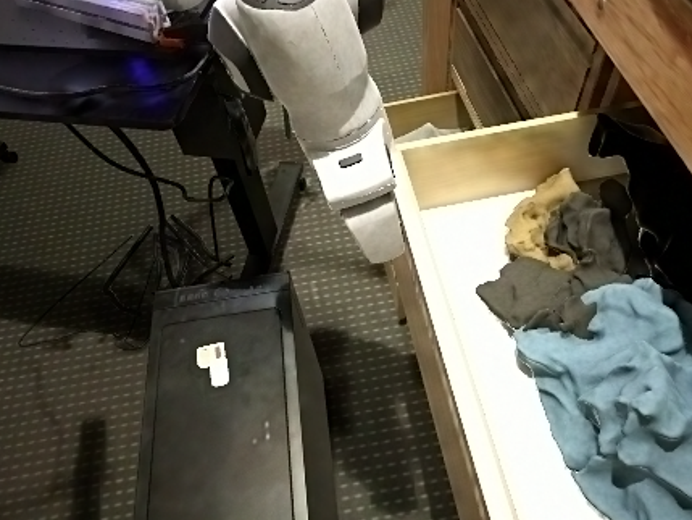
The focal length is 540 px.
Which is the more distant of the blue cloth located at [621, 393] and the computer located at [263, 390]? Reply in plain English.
The computer is the farther one.
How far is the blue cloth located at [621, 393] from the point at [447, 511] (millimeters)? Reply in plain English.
It's about 669 mm.
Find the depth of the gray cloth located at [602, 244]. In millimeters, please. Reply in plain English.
Depth: 706 mm.
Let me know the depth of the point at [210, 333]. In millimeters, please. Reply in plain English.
It's roughly 868 mm from the lens.
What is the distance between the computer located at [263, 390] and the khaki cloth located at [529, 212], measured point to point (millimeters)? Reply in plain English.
I'd say 468 mm.
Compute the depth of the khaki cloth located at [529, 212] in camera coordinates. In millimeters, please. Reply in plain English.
It's roughly 780 mm from the lens.
